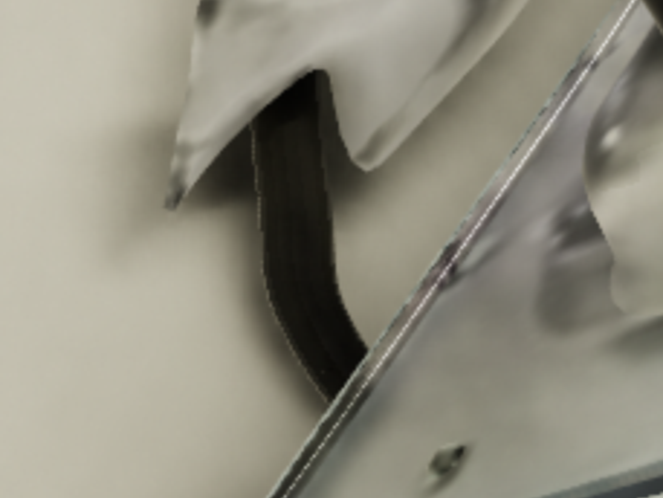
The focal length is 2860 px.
From point <27, 44> to the black power cord located at <369, 36> it is 40 millimeters.
From the lens, the black power cord located at <369, 36> is about 329 millimeters away.
From the camera's viewpoint, the closer of point <600, 406> and point <238, 334> is point <600, 406>.
Depth-wise, of point <464, 470> and point <409, 152>, the nearer is point <464, 470>.
